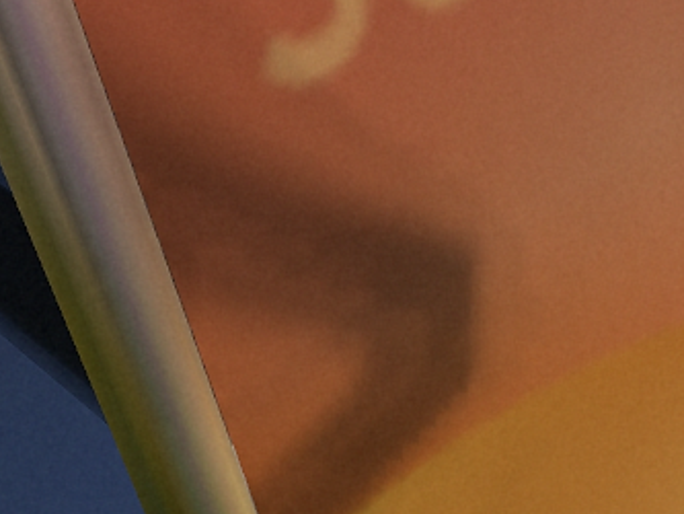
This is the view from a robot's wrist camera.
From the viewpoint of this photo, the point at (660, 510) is 16 centimeters away.
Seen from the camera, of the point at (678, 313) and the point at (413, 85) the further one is the point at (678, 313).
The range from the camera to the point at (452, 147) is 12 centimeters.
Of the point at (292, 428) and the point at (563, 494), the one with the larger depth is the point at (563, 494).
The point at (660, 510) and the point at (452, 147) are 6 centimeters apart.
